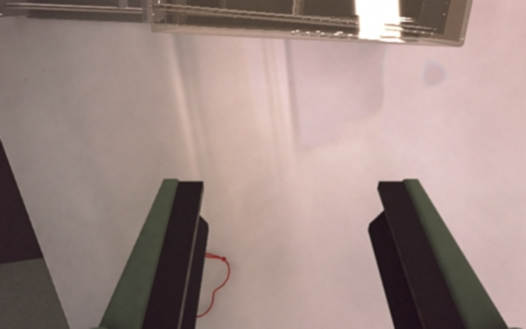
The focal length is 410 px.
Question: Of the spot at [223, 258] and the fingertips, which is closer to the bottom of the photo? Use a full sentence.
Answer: The spot at [223, 258] is nearer the bottom of the photo than the fingertips.

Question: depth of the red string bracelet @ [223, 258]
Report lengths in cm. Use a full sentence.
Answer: Seen from the camera, the red string bracelet @ [223, 258] lies at a depth of 33 centimeters.

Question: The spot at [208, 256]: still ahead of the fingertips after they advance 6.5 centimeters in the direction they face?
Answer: yes

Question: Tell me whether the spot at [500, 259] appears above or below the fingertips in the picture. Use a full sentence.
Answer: In the picture, the spot at [500, 259] is below the fingertips.

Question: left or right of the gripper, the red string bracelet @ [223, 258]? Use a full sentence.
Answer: To line up with the red string bracelet @ [223, 258], the gripper must shift left.

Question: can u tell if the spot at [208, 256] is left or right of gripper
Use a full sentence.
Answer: The spot at [208, 256] lies to the gripper's left.

